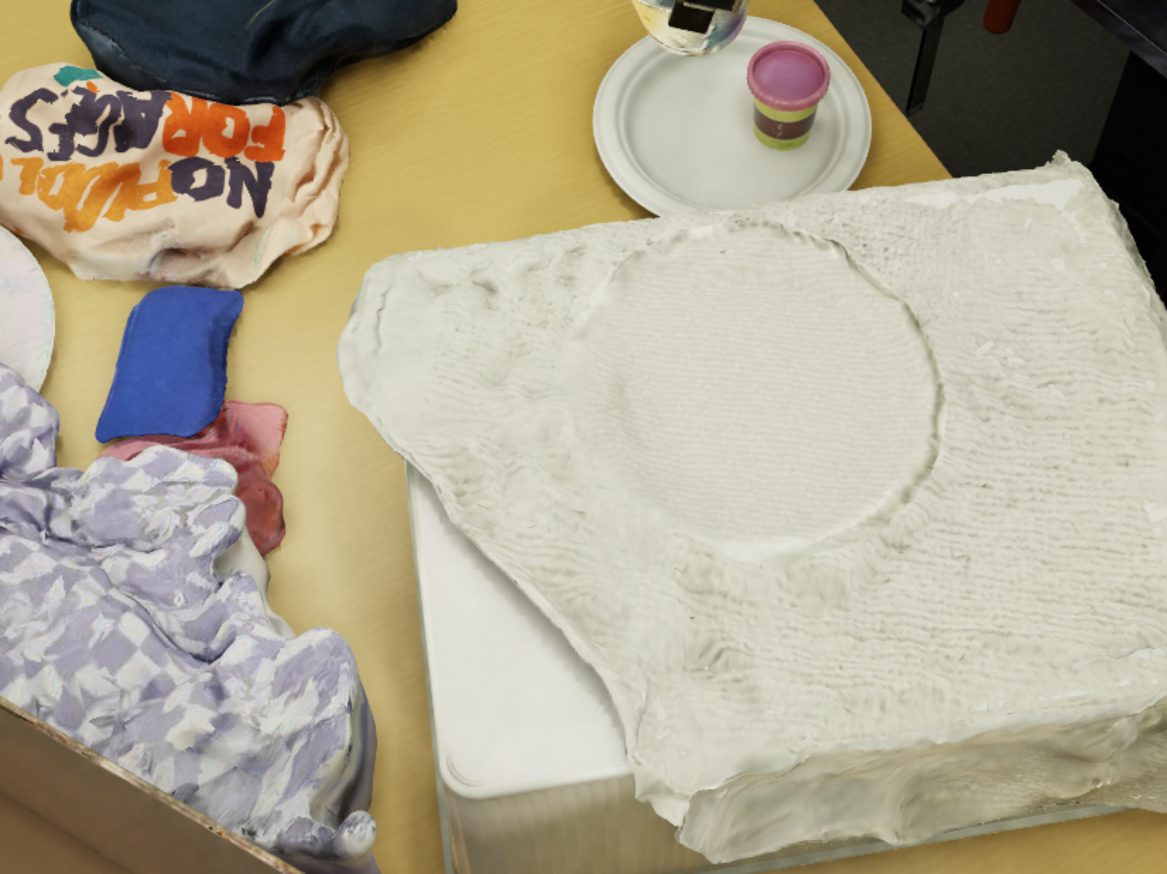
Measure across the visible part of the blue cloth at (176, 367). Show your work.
Actual size ≈ 6.4 cm
Endpoints: (118, 356), (227, 378)
Apparent size = √((227 − 118)² + (378 − 356)²) = 111 px
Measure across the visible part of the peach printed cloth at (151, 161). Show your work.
Actual size ≈ 11.4 cm
Endpoints: (135, 280), (161, 90)
Apparent size = √((161 − 135)² + (280 − 90)²) = 192 px
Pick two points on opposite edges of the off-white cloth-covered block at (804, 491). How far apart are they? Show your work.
Actual size ≈ 29.7 cm
Endpoints: (759, 203), (858, 836)
Apparent size = √((858 − 759)² + (836 − 203)²) = 641 px
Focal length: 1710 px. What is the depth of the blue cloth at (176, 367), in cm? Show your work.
Distance from the camera = focal length × actual size / apparent size = 1710 × 6.4 / 111 = 98.6 cm
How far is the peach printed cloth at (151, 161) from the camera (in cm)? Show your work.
Distance from the camera = focal length × actual size / apparent size = 1710 × 11.4 / 192 = 101.5 cm
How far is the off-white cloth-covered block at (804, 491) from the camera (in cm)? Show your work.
Distance from the camera = focal length × actual size / apparent size = 1710 × 29.7 / 641 = 79.2 cm
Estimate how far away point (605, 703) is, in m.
0.716
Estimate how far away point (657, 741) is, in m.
0.704
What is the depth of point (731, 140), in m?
1.083
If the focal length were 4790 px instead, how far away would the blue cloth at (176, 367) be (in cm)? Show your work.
Distance from the camera = focal length × actual size / apparent size = 4790 × 6.4 / 111 = 276.2 cm
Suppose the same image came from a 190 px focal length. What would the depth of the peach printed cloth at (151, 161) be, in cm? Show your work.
Distance from the camera = focal length × actual size / apparent size = 190 × 11.4 / 192 = 11.3 cm
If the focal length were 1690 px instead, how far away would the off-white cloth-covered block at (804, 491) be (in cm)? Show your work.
Distance from the camera = focal length × actual size / apparent size = 1690 × 29.7 / 641 = 78.3 cm
